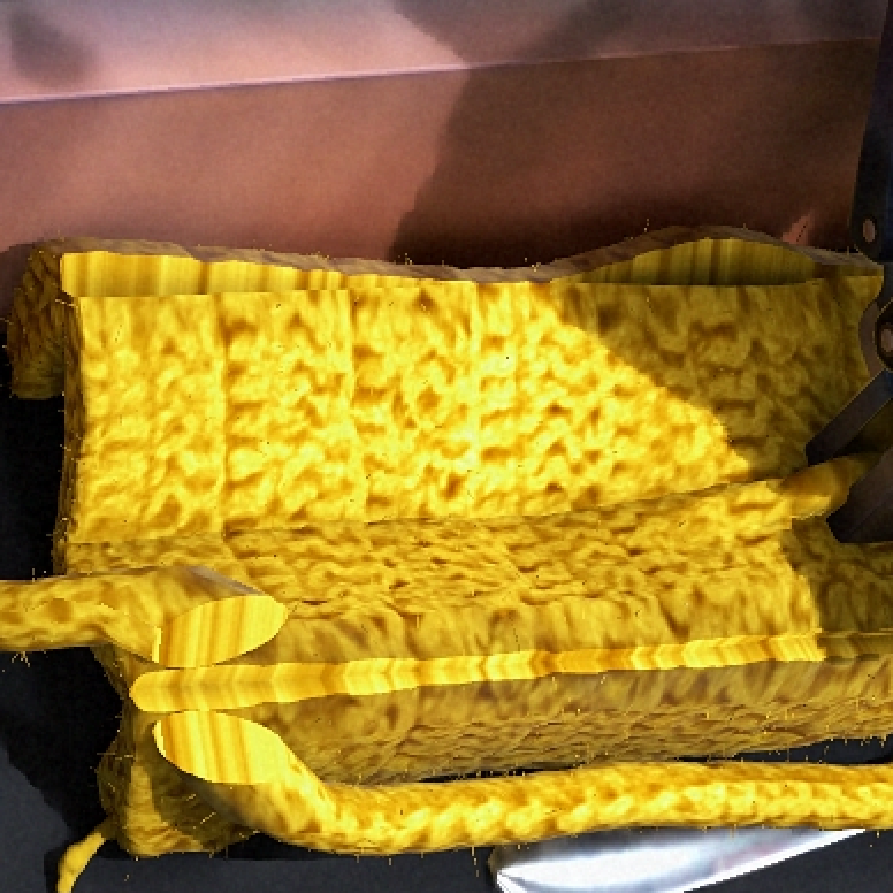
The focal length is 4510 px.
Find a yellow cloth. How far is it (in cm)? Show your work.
Position in the image: (224, 514)
Edge pixels: (659, 228), (706, 830)
Apparent span = sqrt((706 - 659)^2 + (830 - 228)^2) = 604 px
Actual span ≈ 10.8 cm
Distance = focal length * actual span / apparent span = 4510 * 10.8 / 604 = 80.6 cm
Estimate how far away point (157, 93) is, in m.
0.73
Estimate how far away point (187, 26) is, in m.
0.74
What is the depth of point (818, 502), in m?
0.79
